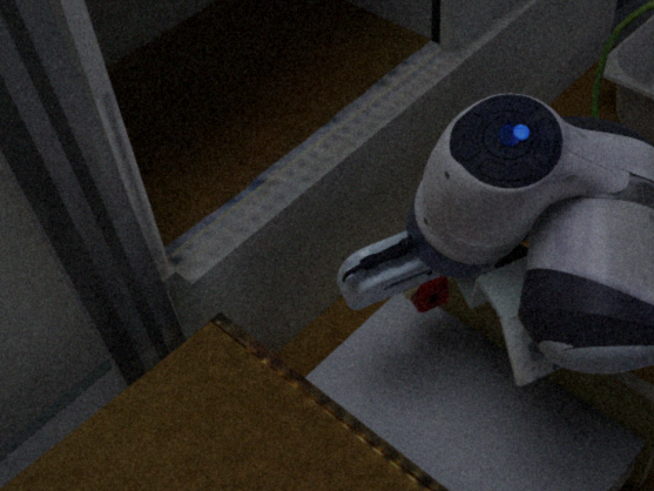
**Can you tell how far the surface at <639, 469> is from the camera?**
88.9 cm

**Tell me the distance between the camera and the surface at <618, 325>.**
54.6 cm

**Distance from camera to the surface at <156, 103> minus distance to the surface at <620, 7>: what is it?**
-78.2 cm

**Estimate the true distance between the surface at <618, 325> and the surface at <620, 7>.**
146.8 cm

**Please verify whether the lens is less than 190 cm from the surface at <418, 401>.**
yep

